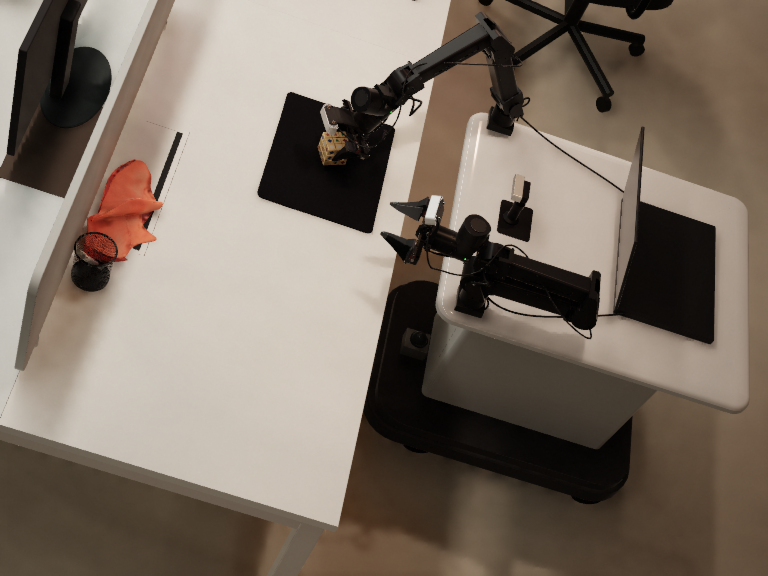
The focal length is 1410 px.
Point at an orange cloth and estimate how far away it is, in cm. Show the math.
Location: (126, 182)
Endpoints: (105, 186), (155, 240)
Span in the image = sqrt((155 - 105)^2 + (240 - 186)^2) = 74 px
True span: about 17.3 cm
Depth = focal length * true span / span in the image = 1410 * 17.3 / 74 = 329.6 cm
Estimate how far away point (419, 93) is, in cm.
363.4
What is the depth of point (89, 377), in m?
2.87
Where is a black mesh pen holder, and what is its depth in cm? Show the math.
Location: (91, 281)
Endpoints: (74, 259), (111, 264)
Span in the image = sqrt((111 - 74)^2 + (264 - 259)^2) = 37 px
True span: about 8.2 cm
Depth = focal length * true span / span in the image = 1410 * 8.2 / 37 = 312.5 cm
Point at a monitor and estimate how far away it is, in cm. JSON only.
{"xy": [48, 67], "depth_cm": 313.0}
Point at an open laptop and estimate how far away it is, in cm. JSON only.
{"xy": [678, 298], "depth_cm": 346.1}
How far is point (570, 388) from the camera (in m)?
3.68
